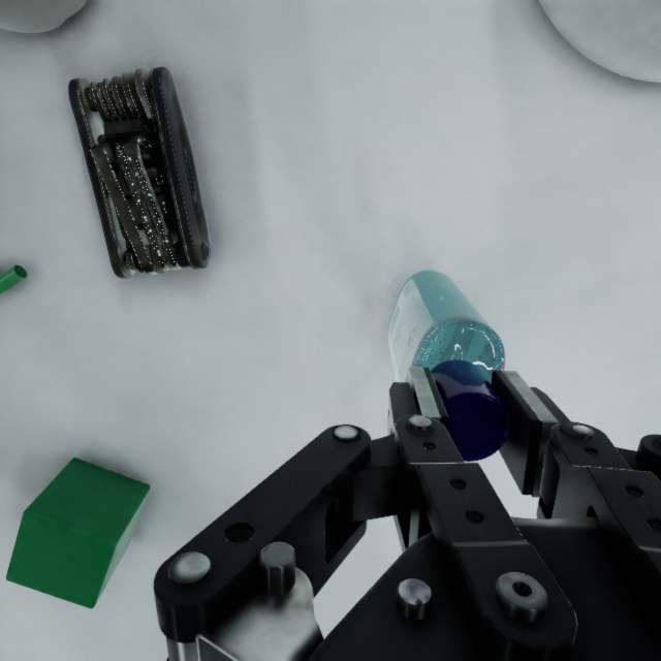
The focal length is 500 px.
Operator: I'd like the distance from the camera to the spot at (61, 14). Answer in inches.
Robot: 8.3
Operator: Distance of the green tube @ (11, 274) from camera < 8 inches? Yes or no?
Robot: No.
Operator: delta depth the green block @ (99, 523) vs the spot at (423, 462)? Answer in inches.
Robot: 6.3
